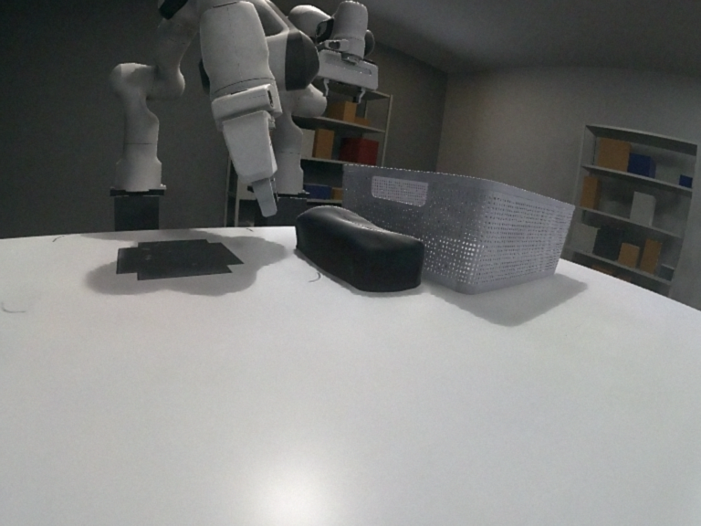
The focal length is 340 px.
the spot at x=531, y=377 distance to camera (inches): 8
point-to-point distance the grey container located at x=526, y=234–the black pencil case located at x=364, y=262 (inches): 9
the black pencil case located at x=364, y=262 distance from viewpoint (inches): 13
